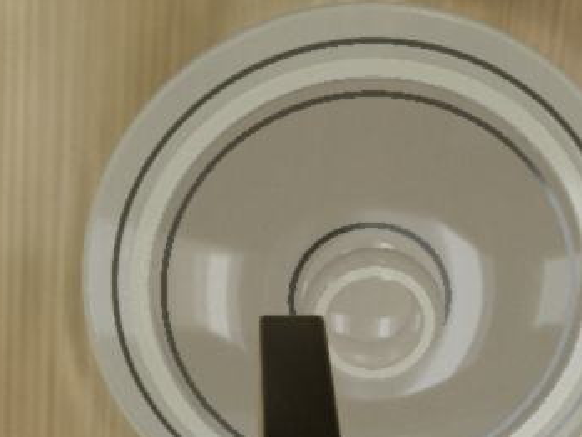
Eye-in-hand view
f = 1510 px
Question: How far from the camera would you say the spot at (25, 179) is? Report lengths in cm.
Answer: 25 centimeters

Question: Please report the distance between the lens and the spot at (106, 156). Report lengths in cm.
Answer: 25 centimeters

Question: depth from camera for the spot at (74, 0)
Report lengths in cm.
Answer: 24 centimeters

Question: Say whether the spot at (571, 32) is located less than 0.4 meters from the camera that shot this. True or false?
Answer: true

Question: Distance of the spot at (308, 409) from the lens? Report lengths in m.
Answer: 0.14 meters

